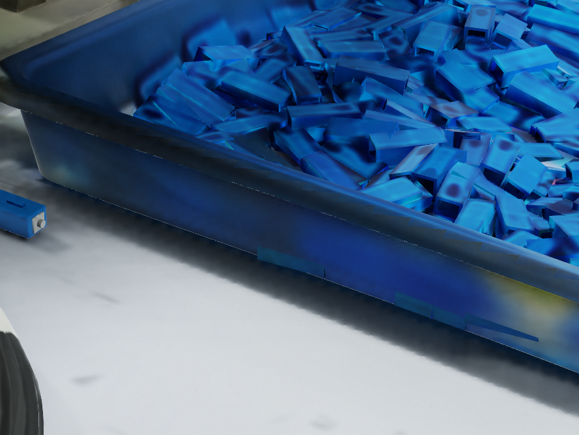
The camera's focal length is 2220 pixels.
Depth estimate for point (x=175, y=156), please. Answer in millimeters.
Approximately 646 millimetres
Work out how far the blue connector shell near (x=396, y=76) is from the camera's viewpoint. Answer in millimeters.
Approximately 743 millimetres
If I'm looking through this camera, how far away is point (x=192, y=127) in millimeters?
Approximately 724 millimetres
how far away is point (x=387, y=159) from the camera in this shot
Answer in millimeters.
Approximately 711 millimetres
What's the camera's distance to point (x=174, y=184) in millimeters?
Approximately 662 millimetres
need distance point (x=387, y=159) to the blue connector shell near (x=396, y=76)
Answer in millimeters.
Approximately 43 millimetres
